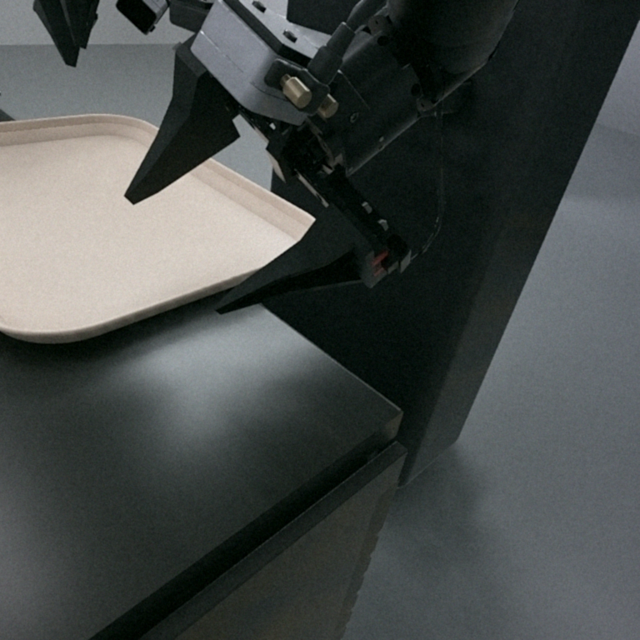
The depth of the spot at (592, 452) exceeds that of the spot at (330, 288) by 42.8 cm.
In the real scene, the spot at (236, 357) and the spot at (340, 368) are separated by 6.1 cm, point to point.
In camera coordinates, the spot at (122, 117) has a depth of 56.5 cm.
Comparing the spot at (97, 555) and the spot at (236, 357), the more distant object is the spot at (236, 357).
